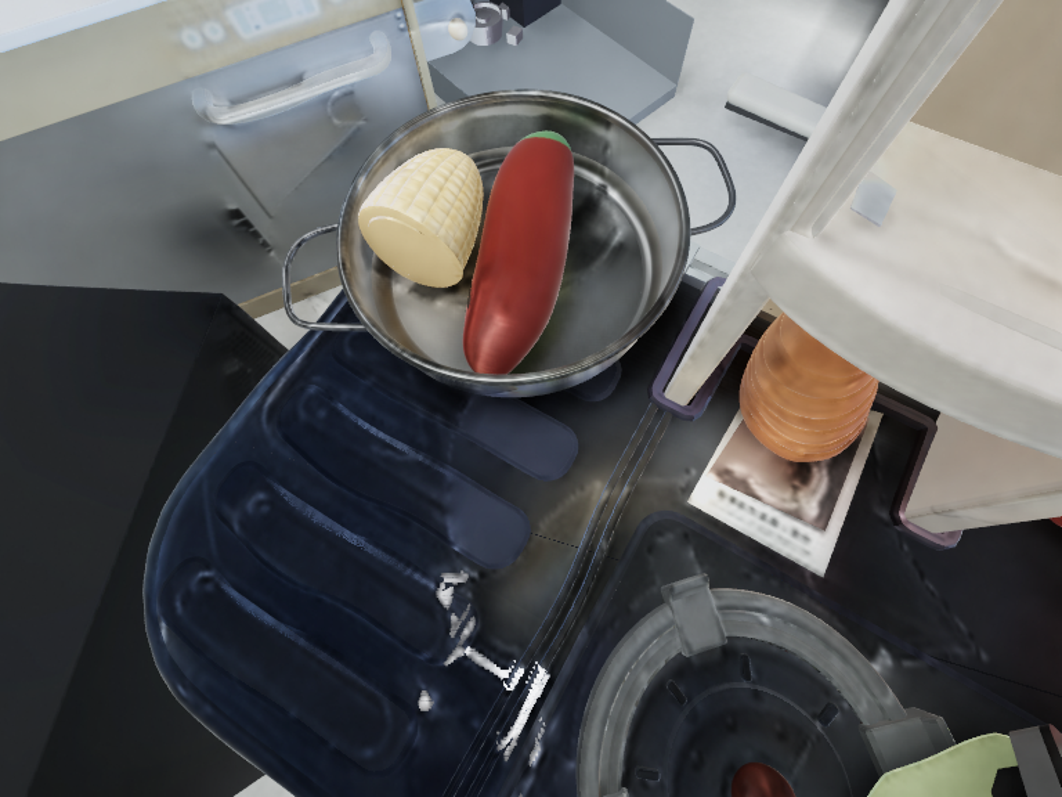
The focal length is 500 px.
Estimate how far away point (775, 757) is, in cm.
11.6
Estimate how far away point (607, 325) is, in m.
0.16
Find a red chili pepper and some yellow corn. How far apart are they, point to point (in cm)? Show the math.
Red chili pepper: pixel (499, 341), depth ≈ 13.9 cm
Yellow corn: pixel (419, 216), depth ≈ 13.7 cm
Gap across the image ≈ 4.0 cm
Depth gap = 13.9 - 13.7 = 0.2 cm
Straight-line distance = √(gap across the image² + depth gap²) = √(4.0² + 0.2²) = 4.0 cm
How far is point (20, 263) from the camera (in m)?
0.55
